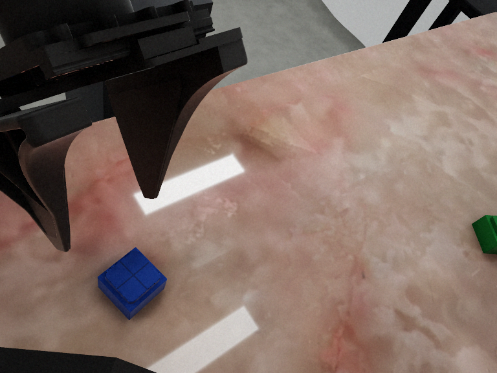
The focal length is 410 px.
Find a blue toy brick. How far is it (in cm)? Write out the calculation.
Position in the image: (130, 296)
Opposite edges: (111, 301), (152, 263)
Span in the image = sqrt((152 - 111)**2 + (301 - 263)**2) = 56 px
Actual span ~ 3.7 cm
Distance from the camera = focal length * actual span / span in the image = 410 * 3.7 / 56 = 27.1 cm
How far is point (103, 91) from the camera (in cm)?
50.9
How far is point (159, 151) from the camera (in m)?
0.24
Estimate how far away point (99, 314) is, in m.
0.27
